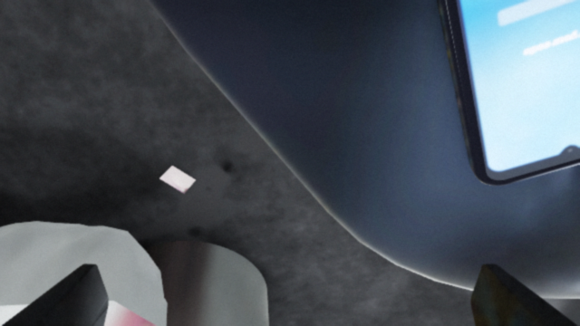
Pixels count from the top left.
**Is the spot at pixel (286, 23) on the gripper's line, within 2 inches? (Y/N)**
Y

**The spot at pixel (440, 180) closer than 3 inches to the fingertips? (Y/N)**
N

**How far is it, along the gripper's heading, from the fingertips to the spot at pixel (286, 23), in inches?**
3.9 inches

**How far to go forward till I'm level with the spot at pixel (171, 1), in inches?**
4.0 inches

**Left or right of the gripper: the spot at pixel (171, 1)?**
Left

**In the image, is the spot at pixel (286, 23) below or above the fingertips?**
Above

